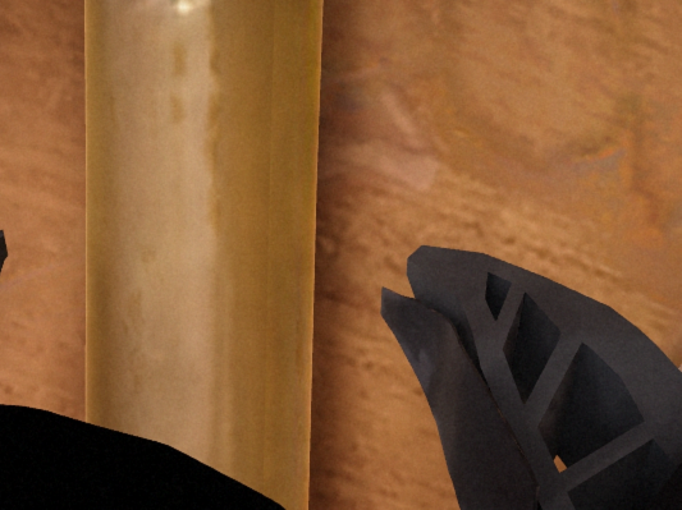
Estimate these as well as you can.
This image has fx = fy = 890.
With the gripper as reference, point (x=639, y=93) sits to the right.
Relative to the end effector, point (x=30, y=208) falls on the left.
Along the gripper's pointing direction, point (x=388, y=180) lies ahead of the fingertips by 0.050 m.
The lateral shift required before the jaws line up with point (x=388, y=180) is 0.037 m right.
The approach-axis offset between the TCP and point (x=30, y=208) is 0.046 m.
